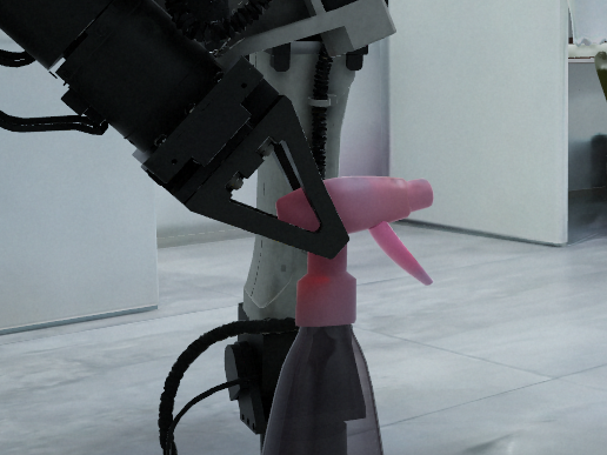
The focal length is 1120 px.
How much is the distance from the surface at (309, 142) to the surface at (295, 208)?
~0.209 meters

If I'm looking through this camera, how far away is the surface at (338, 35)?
It's roughly 0.538 meters from the lens.

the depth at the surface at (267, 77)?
That's 0.728 meters.

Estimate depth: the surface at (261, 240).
I'd say 0.787 meters.

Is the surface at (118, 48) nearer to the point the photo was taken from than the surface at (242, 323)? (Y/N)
Y

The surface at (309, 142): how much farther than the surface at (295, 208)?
Something like 0.203 meters.

